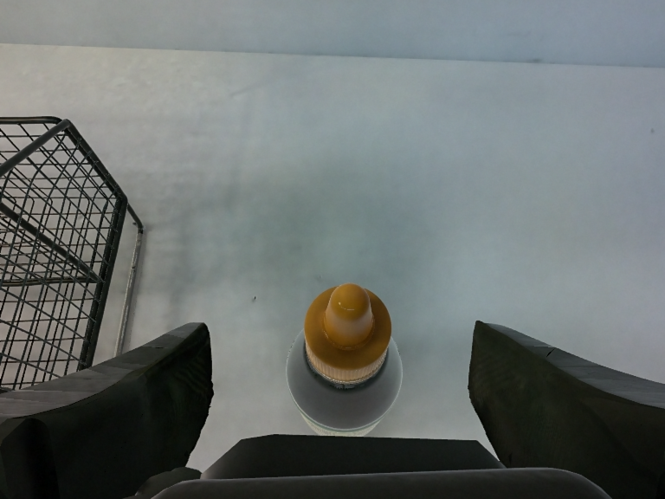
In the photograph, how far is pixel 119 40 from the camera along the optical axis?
430 mm

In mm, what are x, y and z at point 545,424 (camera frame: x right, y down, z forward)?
(38, 31, 78)

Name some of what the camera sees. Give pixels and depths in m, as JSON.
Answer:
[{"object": "black wire rack", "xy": [97, 300], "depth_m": 0.266}]

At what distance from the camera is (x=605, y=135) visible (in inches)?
15.11

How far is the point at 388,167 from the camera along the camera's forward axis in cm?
37.0

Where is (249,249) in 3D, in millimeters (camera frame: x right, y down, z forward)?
(-63, 0, 336)

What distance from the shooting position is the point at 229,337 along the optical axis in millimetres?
306

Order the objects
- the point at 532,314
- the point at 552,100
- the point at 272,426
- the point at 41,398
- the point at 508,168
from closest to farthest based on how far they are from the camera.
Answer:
the point at 41,398
the point at 272,426
the point at 532,314
the point at 508,168
the point at 552,100

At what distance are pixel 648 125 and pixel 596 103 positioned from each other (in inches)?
1.83

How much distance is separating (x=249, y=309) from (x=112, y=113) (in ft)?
0.758

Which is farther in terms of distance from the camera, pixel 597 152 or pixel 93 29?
pixel 93 29

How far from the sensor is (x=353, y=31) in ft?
1.333

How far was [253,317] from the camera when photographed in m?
0.312

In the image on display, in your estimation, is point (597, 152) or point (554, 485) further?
point (597, 152)

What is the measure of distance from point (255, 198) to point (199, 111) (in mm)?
110

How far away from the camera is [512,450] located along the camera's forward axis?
0.094 meters

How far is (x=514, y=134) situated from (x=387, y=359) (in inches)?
11.32

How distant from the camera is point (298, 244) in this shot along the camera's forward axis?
33.8 cm
